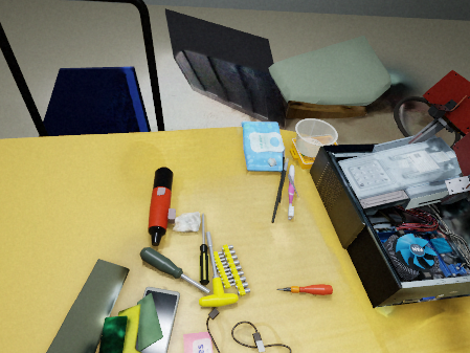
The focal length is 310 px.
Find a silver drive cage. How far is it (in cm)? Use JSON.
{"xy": [410, 164], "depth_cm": 68.9}
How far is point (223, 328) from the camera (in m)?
0.556
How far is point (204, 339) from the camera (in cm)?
53.8
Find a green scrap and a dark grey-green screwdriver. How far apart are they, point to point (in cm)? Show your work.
Green scrap: pixel (152, 325), depth ≈ 53.7 cm
Dark grey-green screwdriver: pixel (163, 266), depth ≈ 59.2 cm
Gap across the image ≈ 9.2 cm
Depth gap = 59.2 - 53.7 = 5.5 cm
Straight-line distance = √(gap across the image² + depth gap²) = √(9.2² + 5.5²) = 10.7 cm
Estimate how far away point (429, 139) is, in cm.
72.3
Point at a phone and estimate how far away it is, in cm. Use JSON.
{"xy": [160, 296], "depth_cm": 57.3}
